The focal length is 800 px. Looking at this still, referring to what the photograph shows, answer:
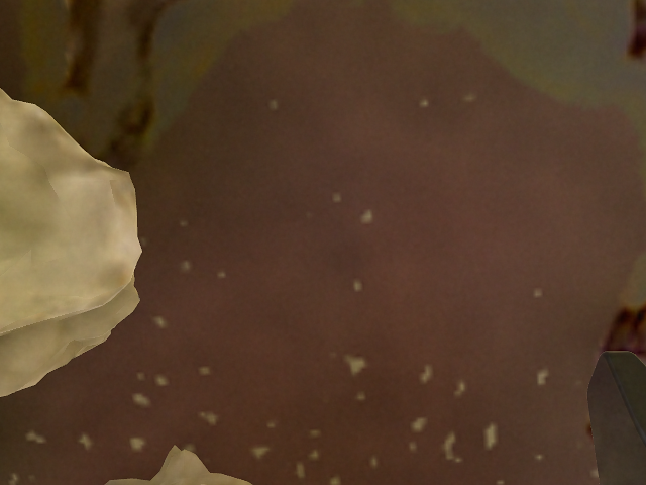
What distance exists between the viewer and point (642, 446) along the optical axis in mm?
95

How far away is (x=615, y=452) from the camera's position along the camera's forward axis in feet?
0.34

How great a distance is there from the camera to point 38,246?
0.436ft

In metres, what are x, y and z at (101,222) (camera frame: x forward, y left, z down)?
(0.134, 0.037, -0.003)

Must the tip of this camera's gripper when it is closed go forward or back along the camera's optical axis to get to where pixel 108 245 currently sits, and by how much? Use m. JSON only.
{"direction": "forward", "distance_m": 0.020}

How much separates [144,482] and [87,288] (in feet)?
0.30

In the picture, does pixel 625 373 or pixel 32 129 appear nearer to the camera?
pixel 625 373

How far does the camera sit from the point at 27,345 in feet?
0.46

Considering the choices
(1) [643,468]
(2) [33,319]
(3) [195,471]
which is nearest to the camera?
(1) [643,468]

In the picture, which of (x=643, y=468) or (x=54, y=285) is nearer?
(x=643, y=468)

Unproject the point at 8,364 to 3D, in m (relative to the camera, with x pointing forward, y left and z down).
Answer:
(0.141, 0.055, 0.021)

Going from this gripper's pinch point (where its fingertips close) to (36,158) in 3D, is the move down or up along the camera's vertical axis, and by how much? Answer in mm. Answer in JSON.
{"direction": "up", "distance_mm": 33}

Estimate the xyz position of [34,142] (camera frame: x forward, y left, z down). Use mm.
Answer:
(138, 50, -17)

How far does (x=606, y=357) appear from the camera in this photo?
107 millimetres

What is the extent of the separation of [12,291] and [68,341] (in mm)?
24

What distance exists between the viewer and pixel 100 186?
13.5 centimetres

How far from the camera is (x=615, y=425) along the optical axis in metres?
0.10

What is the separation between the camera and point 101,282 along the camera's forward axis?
13.2 cm

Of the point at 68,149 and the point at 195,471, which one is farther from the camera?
the point at 195,471

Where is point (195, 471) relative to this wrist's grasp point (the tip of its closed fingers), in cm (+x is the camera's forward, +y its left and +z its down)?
(8.7, 2.6, 3.9)

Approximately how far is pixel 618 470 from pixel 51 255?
0.09m

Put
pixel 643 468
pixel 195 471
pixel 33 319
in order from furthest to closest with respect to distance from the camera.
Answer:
pixel 195 471 > pixel 33 319 > pixel 643 468

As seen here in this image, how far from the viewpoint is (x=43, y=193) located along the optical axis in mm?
135

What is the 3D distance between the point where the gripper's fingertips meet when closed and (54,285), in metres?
0.04

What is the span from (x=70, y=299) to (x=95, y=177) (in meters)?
0.02
